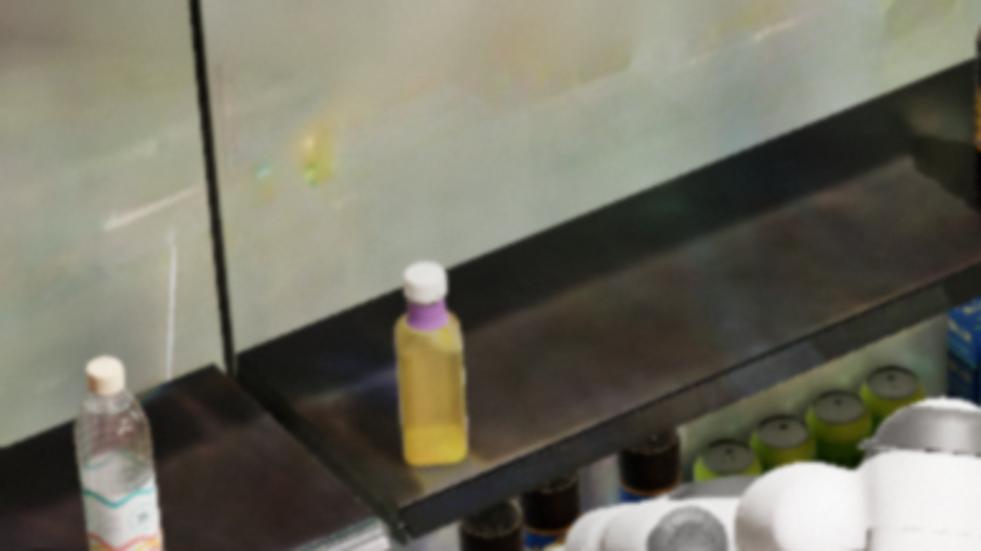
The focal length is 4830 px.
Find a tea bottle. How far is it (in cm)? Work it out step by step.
Location: (428, 351)
Edges: (396, 365), (462, 361)
Size in pixels = √((462 - 396)² + (365 - 361)²) = 66 px
Physical size ≈ 5.6 cm
Depth = focal length · physical size / size in pixels = 4830 · 5.6 / 66 = 409.8 cm
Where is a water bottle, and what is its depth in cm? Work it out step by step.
Location: (113, 509)
Edges: (81, 482), (154, 474)
Size in pixels = √((154 - 81)² + (482 - 474)²) = 73 px
Physical size ≈ 6.0 cm
Depth = focal length · physical size / size in pixels = 4830 · 6.0 / 73 = 397.0 cm
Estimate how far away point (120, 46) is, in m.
4.127
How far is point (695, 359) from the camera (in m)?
4.353
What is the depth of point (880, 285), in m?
4.437
